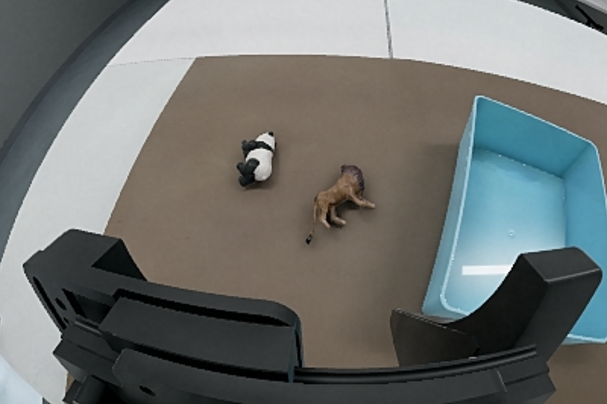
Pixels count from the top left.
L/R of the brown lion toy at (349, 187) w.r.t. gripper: right
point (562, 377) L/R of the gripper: right
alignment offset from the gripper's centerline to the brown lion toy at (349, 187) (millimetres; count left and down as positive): -25, 40
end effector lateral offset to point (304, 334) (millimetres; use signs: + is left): 33
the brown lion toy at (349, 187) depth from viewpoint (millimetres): 400
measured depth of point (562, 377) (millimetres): 261
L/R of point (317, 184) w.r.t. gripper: left
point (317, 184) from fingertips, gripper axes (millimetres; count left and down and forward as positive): 21, 54, 296
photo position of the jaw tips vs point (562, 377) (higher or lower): higher
